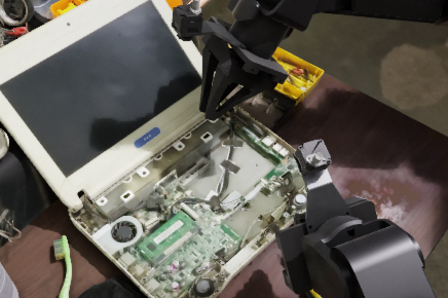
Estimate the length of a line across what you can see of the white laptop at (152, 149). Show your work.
Real size ≈ 37.0 cm
Opposite edges: (44, 23), (249, 262)
Size in pixels = √((249 − 44)² + (262 − 23)²) = 315 px
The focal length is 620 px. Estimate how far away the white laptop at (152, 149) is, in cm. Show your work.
Distance from the camera = focal length × real size / size in pixels = 620 × 37.0 / 315 = 72.8 cm
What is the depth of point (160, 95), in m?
0.794
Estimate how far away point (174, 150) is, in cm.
79.8
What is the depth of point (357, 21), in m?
2.111
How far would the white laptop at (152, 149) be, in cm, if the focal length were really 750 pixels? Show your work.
Distance from the camera = focal length × real size / size in pixels = 750 × 37.0 / 315 = 88.1 cm
